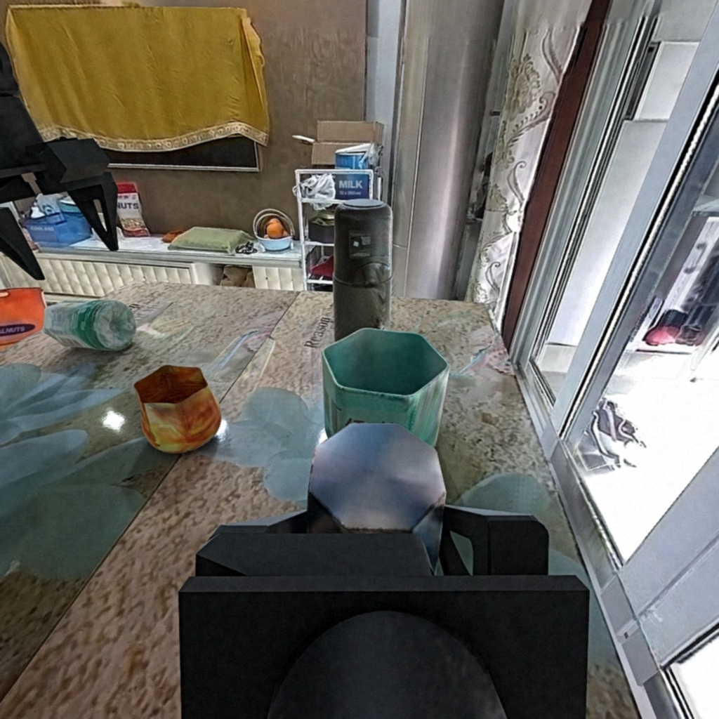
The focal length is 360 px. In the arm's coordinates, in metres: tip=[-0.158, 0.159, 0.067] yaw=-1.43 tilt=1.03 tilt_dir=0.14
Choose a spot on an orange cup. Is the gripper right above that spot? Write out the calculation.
Orange cup: pixel (174, 424)
Where the gripper would land: (367, 588)
Error right in the picture ≈ -0.166 m
Error up in the picture ≈ 0.112 m
Picture right, in the arm's axes = (cos(yaw), sin(yaw)) = (cos(-1.43), sin(-1.43)) = (0.140, -0.990)
Picture up, in the arm's axes = (-sin(yaw), cos(yaw)) = (0.990, 0.140)
Move = error right × picture right + error up × picture up = -0.166 × (0.140, -0.990) + 0.112 × (0.990, 0.140) = (0.088, 0.180) m
New position = tip + move = (-0.158, 0.159) + (0.088, 0.180) = (-0.070, 0.339) m
Length of the move = √(0.088² + 0.180²) = 0.200 m
Lined up (within 0.02 m)? 0.200 ≥ 0.02, so no
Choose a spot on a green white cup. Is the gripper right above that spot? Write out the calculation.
Green white cup: pixel (88, 327)
Where the gripper would land: (367, 588)
Error right in the picture ≈ -0.336 m
Error up in the picture ≈ 0.269 m
Picture right, in the arm's axes = (cos(yaw), sin(yaw)) = (cos(-1.43), sin(-1.43)) = (0.140, -0.990)
Picture up, in the arm's axes = (-sin(yaw), cos(yaw)) = (0.990, 0.140)
Move = error right × picture right + error up × picture up = -0.336 × (0.140, -0.990) + 0.269 × (0.990, 0.140) = (0.219, 0.370) m
New position = tip + move = (-0.158, 0.159) + (0.219, 0.370) = (0.061, 0.529) m
Length of the move = √(0.219² + 0.370²) = 0.430 m
Lined up (within 0.02 m)? 0.430 ≥ 0.02, so no
